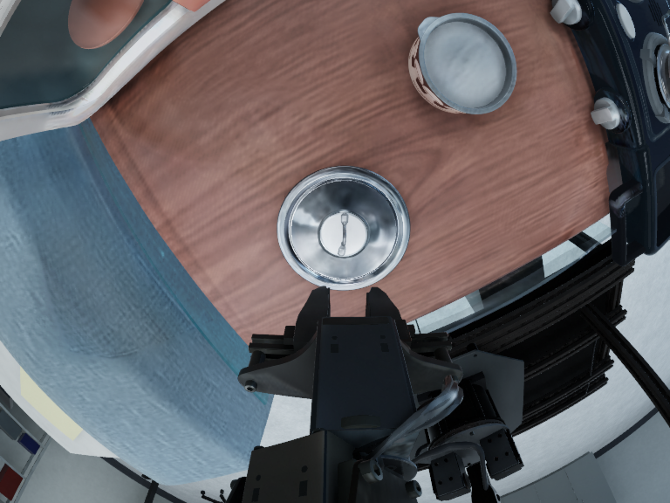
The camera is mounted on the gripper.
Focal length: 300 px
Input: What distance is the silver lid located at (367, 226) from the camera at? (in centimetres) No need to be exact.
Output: 21cm
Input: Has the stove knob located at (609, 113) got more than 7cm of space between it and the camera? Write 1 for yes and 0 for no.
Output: 1
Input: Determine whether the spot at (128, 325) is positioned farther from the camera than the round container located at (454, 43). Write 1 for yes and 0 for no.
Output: 1
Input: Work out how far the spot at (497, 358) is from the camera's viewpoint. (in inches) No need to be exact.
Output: 12in
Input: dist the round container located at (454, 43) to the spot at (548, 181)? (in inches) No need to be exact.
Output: 5in
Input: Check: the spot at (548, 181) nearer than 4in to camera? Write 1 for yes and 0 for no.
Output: 0
